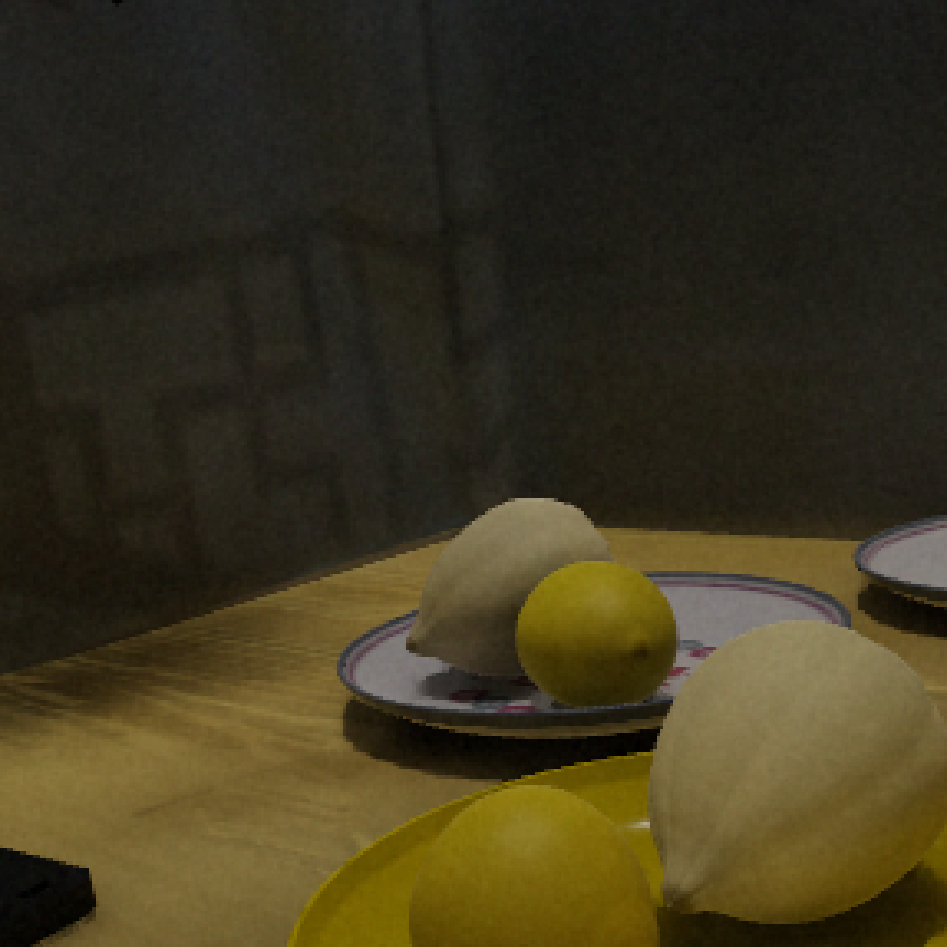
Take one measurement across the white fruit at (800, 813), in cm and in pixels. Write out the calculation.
Physical span: about 6.9 cm
Endpoints: (800, 620), (800, 923)
Span in pixels = 923 - 620 = 303 px
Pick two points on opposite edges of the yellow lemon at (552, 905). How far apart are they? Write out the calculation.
Physical span: about 5.1 cm
Endpoints: (413, 941), (649, 881)
Span in pixels = sqrt((649 - 413)^2 + (941 - 881)^2) = 244 px
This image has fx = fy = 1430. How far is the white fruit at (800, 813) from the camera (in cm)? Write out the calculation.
Depth = focal length * physical span / span in pixels = 1430 * 6.9 / 303 = 32.6 cm
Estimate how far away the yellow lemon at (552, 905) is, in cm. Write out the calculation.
Depth = focal length * physical span / span in pixels = 1430 * 5.1 / 244 = 29.9 cm
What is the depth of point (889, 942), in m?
0.328
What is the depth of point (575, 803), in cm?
30.4
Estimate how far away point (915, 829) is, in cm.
32.1
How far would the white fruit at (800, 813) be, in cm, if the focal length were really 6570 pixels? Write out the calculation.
Depth = focal length * physical span / span in pixels = 6570 * 6.9 / 303 = 149.6 cm
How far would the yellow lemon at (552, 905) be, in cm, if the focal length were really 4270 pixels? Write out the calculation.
Depth = focal length * physical span / span in pixels = 4270 * 5.1 / 244 = 89.2 cm
